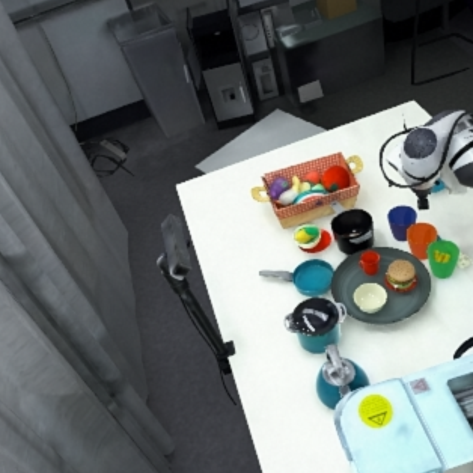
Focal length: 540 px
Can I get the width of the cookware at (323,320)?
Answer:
0.11 meters
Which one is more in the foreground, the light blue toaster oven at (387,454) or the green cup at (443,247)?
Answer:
the light blue toaster oven
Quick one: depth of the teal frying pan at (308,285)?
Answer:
1.46 meters
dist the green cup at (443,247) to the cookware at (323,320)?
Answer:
0.38 meters
